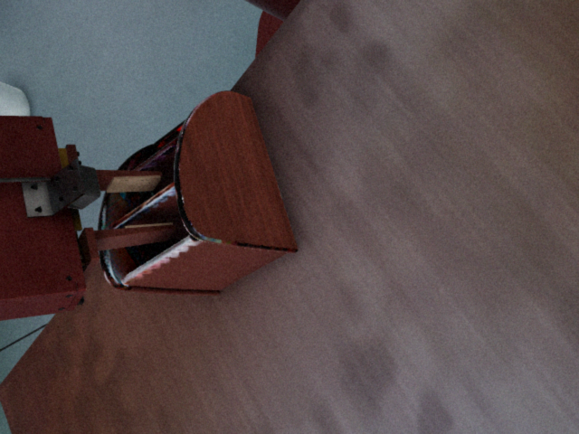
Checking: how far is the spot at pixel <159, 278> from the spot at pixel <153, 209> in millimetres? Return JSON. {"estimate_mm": 56}
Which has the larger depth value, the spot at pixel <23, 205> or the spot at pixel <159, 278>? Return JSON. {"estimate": "spot at pixel <159, 278>"}
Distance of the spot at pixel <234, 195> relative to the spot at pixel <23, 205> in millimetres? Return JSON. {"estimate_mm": 157}
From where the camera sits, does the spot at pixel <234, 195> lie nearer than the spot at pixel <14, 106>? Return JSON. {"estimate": true}
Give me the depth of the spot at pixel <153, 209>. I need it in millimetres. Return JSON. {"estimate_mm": 557}
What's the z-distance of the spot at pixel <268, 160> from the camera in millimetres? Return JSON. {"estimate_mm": 620}
